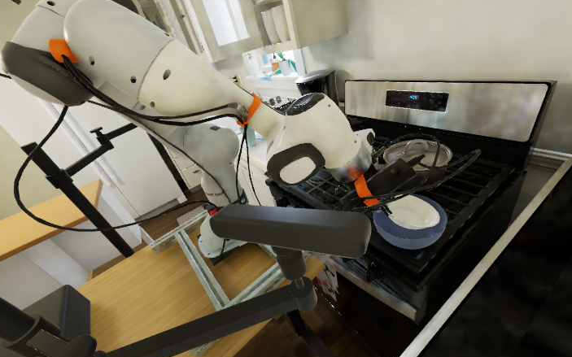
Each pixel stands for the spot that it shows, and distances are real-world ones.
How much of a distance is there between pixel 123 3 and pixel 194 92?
199 millimetres

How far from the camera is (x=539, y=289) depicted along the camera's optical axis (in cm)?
46.7

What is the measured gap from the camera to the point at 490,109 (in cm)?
72.7

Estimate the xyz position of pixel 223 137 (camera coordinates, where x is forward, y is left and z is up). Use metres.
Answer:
(0.590, 0.155, 0.103)

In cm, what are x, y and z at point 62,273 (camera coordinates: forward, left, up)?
(139.0, 129.0, -55.1)

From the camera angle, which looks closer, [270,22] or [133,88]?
[133,88]

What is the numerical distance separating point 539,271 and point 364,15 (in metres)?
1.131

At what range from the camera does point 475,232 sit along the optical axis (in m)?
0.656

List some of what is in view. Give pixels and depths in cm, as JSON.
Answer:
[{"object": "glass cupboard door", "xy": [232, 32], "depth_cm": 119.2}, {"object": "stove grate", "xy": [418, 263], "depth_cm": 54.2}]

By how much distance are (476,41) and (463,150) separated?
0.372 m

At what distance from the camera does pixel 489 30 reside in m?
0.745

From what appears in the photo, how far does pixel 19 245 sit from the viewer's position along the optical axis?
1.181m

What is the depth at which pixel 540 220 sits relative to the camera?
58.9 centimetres

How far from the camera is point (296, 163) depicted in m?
0.413

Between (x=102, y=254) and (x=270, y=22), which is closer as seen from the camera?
(x=270, y=22)

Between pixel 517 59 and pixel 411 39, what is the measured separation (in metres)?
0.371

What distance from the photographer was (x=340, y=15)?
3.691ft
